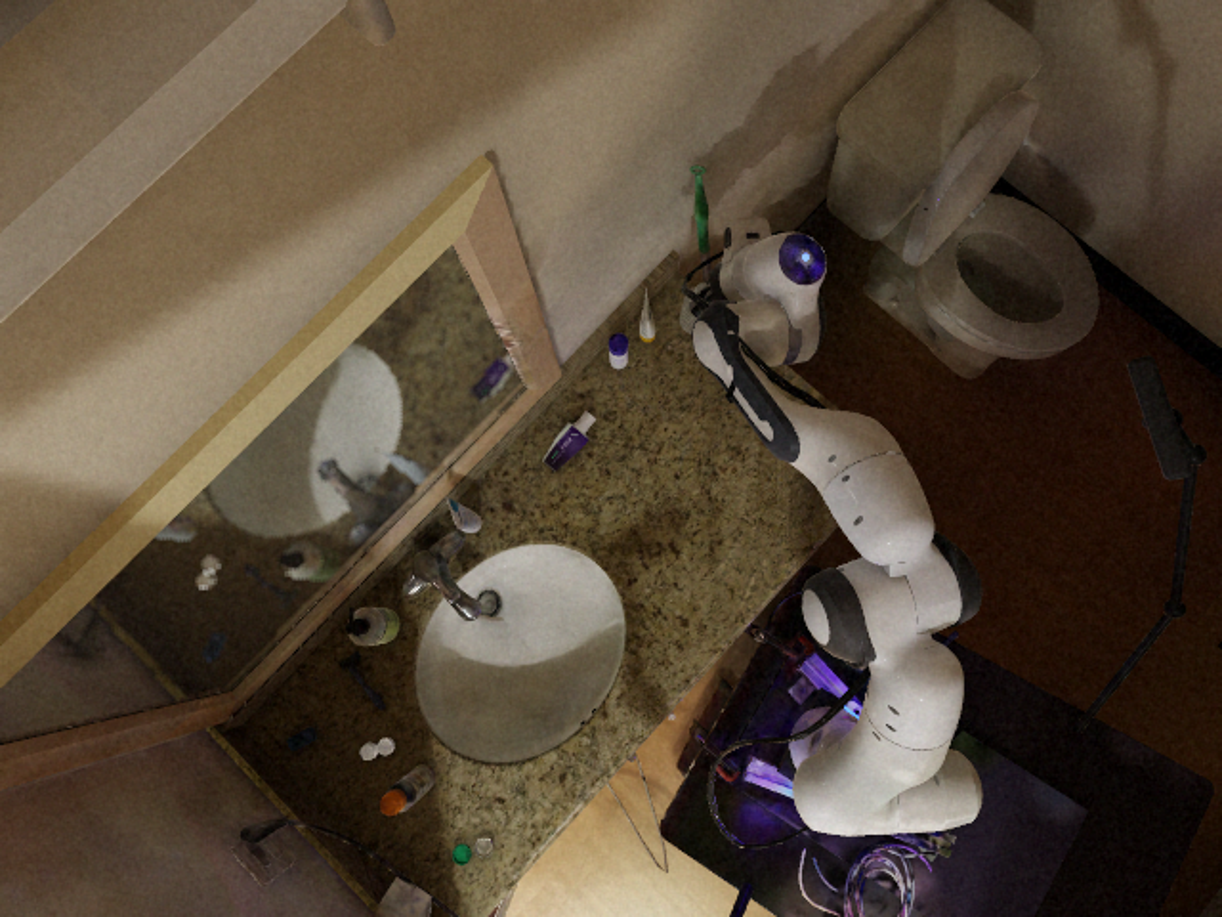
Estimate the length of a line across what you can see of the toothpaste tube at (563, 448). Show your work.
True size ≈ 8.9 cm
Edge pixels: (550, 465), (579, 429)
Apparent size = √((579 − 550)² + (465 − 429)²) = 46 px
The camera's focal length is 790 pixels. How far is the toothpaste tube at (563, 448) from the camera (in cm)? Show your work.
Depth = focal length × true size / apparent size = 790 × 8.9 / 46 = 152.8 cm
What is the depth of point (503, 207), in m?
0.817
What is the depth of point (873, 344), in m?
2.414
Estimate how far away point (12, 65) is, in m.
0.330
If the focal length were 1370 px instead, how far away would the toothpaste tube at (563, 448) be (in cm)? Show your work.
Depth = focal length × true size / apparent size = 1370 × 8.9 / 46 = 265.1 cm
